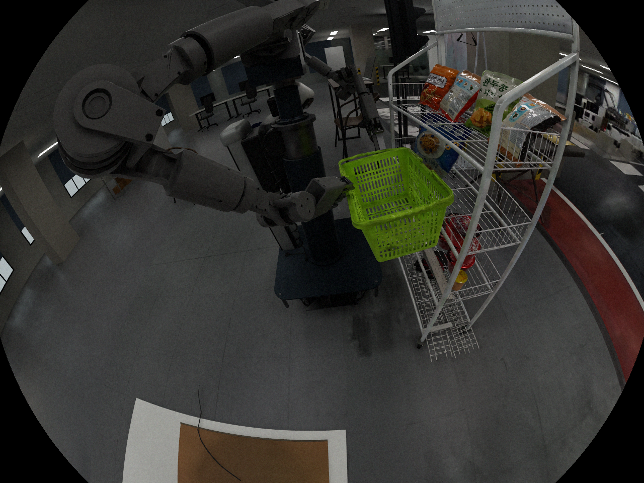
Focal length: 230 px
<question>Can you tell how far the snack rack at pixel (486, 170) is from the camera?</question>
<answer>The snack rack at pixel (486, 170) sits 37 cm from the camera.</answer>
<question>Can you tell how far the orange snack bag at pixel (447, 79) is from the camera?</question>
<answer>The orange snack bag at pixel (447, 79) sits 67 cm from the camera.</answer>
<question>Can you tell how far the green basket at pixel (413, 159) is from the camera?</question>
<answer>The green basket at pixel (413, 159) sits 67 cm from the camera.</answer>
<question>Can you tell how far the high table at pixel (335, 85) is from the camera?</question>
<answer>The high table at pixel (335, 85) sits 179 cm from the camera.</answer>
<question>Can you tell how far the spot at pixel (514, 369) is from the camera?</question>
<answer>The spot at pixel (514, 369) sits 74 cm from the camera.</answer>
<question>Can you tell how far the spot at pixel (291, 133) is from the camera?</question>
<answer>The spot at pixel (291, 133) sits 72 cm from the camera.</answer>
